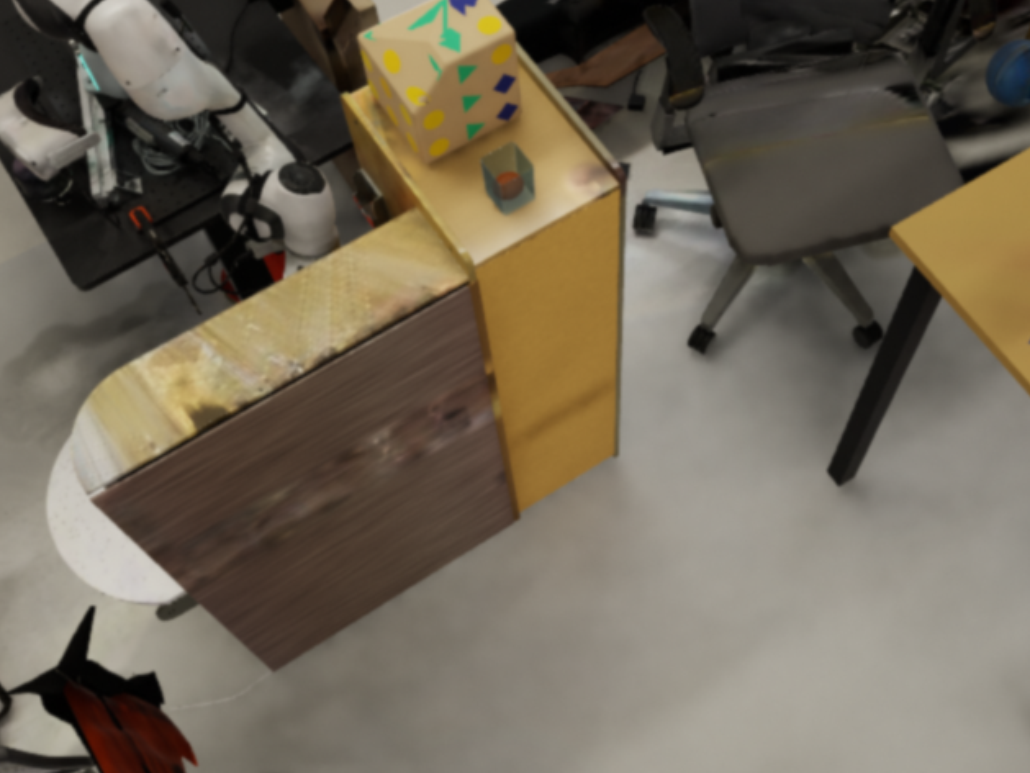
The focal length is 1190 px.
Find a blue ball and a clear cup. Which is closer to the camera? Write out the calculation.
Blue ball: at (1007, 74), depth ≈ 297.7 cm
Clear cup: at (511, 159), depth ≈ 177.5 cm
Depths: 177.5 < 297.7
Answer: clear cup
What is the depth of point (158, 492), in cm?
172.5
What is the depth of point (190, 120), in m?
2.212
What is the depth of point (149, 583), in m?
2.031
